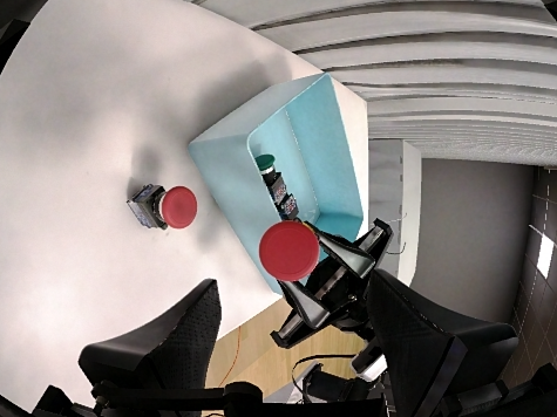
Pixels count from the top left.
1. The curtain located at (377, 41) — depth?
16.4 in
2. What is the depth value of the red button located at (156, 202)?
9.2 in
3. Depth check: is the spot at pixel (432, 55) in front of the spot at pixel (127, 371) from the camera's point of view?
no
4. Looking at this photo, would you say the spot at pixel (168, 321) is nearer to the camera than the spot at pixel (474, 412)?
no
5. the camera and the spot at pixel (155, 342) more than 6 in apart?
no
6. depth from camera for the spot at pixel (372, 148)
66.8 in
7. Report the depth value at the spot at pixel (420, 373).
2.5 in
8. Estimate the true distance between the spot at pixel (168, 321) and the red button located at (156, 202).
6.9 in
